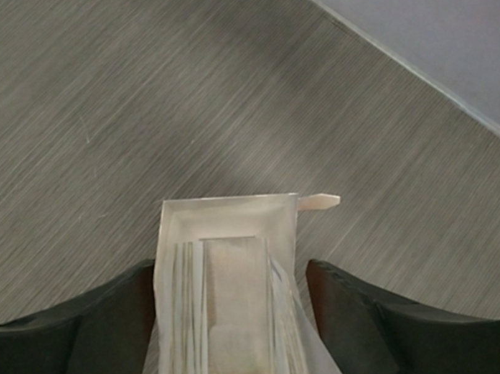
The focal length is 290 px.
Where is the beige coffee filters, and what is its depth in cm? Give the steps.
Pixel: (235, 361)
Opposite edges: (169, 357), (306, 357)
Apparent size = 306 - 169 = 137 px
Actual size: about 5.9 cm
Depth = focal length * actual size / apparent size = 290 * 5.9 / 137 = 12.5 cm
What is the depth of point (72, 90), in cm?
26.9
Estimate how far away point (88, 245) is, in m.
0.243
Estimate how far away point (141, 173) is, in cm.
25.4
